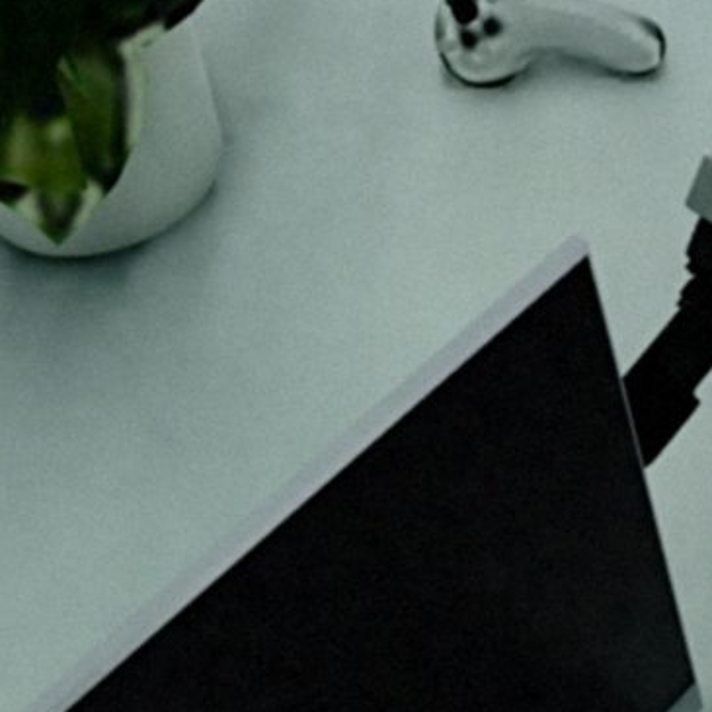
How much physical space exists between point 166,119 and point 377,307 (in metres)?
0.146

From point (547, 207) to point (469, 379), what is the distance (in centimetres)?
42.6

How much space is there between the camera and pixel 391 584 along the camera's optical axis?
0.419 m

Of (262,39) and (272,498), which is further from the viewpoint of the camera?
(262,39)

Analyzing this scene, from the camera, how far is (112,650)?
1.177 ft

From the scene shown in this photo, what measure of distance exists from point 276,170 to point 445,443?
0.488 metres

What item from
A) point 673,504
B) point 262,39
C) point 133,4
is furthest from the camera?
point 262,39

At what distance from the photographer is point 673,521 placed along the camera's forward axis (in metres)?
0.673

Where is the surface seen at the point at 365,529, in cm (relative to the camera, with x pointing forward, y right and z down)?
(40.3, 0.2, 4.5)

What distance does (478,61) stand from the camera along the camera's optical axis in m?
0.877

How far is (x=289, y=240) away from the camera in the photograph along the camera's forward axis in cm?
83.9

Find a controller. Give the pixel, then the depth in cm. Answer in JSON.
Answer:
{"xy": [515, 22], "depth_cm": 85.5}

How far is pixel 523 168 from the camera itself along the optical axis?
0.842 meters

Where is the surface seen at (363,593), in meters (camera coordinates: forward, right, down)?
(0.413, 0.002, 0.063)

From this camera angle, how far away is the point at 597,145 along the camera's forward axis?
844 millimetres

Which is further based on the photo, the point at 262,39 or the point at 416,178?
the point at 262,39

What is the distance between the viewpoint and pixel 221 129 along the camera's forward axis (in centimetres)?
91.1

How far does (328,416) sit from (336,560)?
354 millimetres
